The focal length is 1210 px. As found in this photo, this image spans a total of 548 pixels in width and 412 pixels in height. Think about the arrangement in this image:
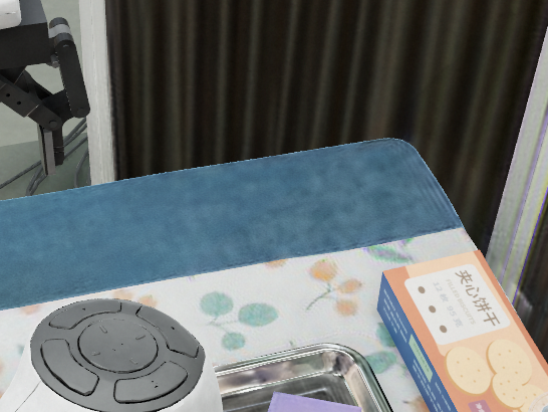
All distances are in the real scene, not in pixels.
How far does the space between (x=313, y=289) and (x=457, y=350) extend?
0.546 feet

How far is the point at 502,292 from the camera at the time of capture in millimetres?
1068

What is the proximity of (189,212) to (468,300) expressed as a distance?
302 millimetres

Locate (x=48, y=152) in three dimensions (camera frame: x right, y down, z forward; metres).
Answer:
(-0.142, -0.034, 0.759)

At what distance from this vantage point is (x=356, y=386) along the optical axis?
1030 millimetres

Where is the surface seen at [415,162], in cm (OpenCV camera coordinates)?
(14.8, -4.6, 127.9)

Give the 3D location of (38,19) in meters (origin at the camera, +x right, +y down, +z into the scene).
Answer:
(-0.121, -0.095, 0.620)

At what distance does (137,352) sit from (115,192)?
2.483ft

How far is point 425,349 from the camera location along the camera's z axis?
40.02 inches

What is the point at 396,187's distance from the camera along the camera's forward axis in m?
1.247

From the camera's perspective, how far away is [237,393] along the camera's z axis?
1027 millimetres

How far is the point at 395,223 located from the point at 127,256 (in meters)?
0.268

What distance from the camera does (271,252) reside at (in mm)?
1165

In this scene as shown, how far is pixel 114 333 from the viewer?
48.2 centimetres

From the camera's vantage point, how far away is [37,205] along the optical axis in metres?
1.201

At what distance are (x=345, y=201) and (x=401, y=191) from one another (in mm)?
61

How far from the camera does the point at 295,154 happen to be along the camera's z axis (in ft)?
4.200
